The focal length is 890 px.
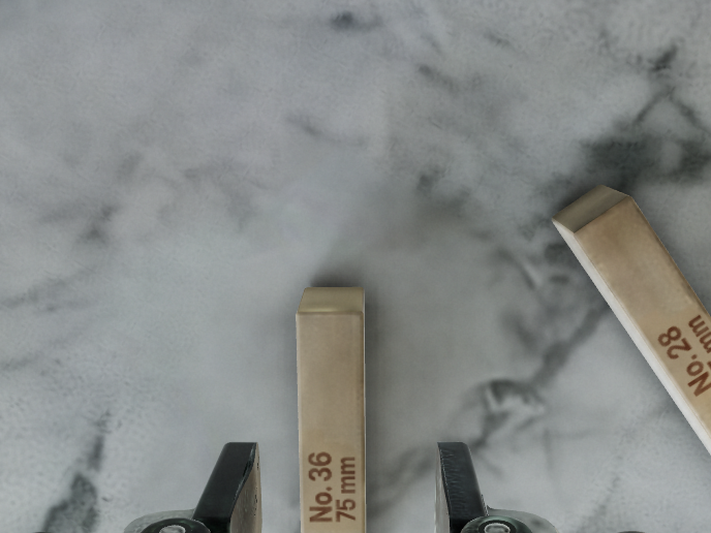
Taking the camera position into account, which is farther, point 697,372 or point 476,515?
point 697,372

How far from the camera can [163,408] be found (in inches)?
8.77

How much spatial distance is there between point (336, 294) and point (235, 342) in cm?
3.1

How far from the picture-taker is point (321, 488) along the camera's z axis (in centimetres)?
19.9

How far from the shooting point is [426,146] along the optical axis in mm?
209

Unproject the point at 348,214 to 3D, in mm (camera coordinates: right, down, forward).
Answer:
(-2, -12, 213)

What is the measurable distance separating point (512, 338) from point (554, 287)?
16 mm

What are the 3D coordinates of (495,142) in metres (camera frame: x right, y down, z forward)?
(0.033, -0.029, 0.209)

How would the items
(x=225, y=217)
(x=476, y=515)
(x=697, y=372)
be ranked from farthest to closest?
1. (x=225, y=217)
2. (x=697, y=372)
3. (x=476, y=515)

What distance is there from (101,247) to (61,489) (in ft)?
0.209

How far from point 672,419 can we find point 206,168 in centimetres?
13.0

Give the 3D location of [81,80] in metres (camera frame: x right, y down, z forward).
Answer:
(-0.064, -0.043, 0.208)

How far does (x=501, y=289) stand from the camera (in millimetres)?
216

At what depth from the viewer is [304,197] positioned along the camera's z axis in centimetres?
21.2

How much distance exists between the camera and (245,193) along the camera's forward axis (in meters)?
0.212

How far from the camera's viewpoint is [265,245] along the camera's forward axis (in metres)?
0.214

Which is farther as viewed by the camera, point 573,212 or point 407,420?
point 407,420

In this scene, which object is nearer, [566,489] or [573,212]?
[573,212]

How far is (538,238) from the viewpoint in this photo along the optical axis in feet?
0.699

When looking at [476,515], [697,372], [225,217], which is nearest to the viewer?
[476,515]

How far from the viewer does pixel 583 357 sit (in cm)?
21.9

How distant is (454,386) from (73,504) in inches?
3.99

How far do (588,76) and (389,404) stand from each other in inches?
3.62
